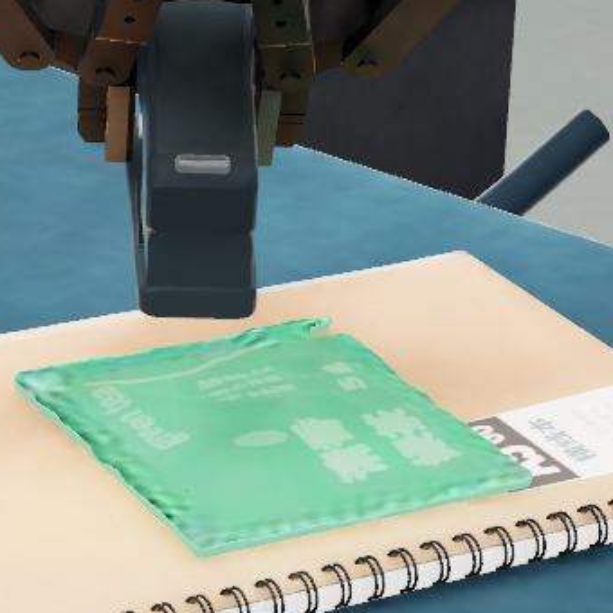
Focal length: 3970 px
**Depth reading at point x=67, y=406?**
95.4 cm.

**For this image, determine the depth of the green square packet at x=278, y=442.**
93.7 cm.

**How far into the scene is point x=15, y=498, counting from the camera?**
91.6 cm.

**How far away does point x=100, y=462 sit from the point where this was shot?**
93.1 cm.

